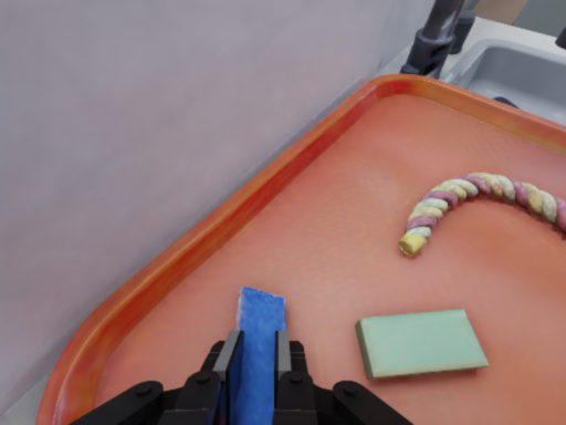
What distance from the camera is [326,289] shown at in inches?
6.99

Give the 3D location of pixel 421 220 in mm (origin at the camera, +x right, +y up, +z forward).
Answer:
(95, -6, 189)

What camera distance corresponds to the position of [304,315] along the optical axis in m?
0.168

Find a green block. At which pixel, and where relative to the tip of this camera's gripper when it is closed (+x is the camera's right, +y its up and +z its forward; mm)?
[459, 348], offset (104, 0, 9)

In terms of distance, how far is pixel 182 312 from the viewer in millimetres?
169

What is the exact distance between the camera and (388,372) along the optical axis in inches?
5.45

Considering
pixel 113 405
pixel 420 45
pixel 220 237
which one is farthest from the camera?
pixel 420 45

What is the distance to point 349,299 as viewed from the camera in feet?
0.571

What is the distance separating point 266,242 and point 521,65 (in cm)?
44.4

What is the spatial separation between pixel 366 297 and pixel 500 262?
0.098m

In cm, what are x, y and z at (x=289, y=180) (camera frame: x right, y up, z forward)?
(0.5, 2.6, 22.8)

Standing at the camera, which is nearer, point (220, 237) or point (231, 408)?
point (231, 408)

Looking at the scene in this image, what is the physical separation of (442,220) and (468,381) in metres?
0.105

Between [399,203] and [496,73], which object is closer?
[399,203]

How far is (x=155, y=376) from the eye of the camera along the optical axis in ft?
0.491

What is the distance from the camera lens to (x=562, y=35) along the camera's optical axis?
0.248 meters

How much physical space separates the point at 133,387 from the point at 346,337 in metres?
0.111

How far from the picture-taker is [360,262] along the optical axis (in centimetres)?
18.8
